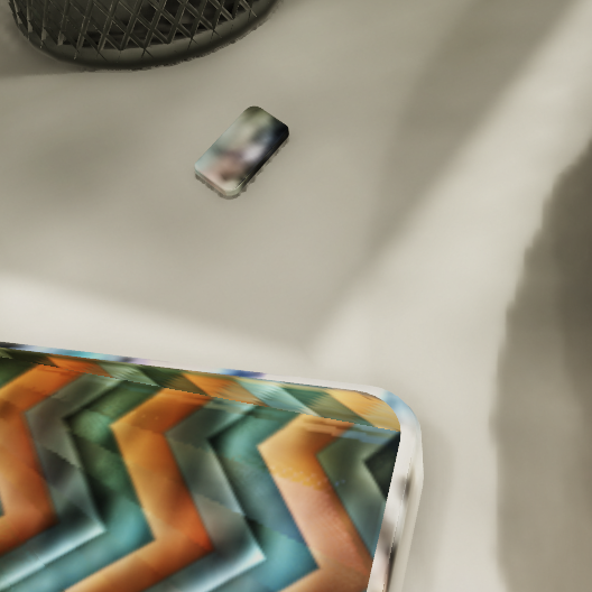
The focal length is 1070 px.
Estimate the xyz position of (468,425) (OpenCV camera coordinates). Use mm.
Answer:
(27, 20, 167)

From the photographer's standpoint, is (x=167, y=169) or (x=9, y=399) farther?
(x=167, y=169)

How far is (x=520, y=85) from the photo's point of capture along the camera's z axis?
22.6 cm

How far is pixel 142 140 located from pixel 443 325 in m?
0.083

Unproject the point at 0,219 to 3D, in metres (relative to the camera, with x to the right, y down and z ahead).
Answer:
(-0.059, -0.015, 0.216)

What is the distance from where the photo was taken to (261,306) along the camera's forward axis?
0.191m

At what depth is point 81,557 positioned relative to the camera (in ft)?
0.462

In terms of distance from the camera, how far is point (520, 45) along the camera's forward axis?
9.29 inches

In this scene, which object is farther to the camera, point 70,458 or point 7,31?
point 7,31

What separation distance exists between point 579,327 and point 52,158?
0.379 feet

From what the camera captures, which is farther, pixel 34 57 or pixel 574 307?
pixel 34 57

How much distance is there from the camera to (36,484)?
0.150 metres

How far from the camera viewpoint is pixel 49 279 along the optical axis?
0.662 feet

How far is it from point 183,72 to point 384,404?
11.9 cm

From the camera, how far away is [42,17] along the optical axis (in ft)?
0.845

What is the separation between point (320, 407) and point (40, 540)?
4.2 cm

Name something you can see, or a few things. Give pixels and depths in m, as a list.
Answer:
- wire pen cup [113,6]: 0.234 m
- small rectangular block [232,172]: 0.214 m

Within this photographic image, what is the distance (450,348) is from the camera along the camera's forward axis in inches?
7.04
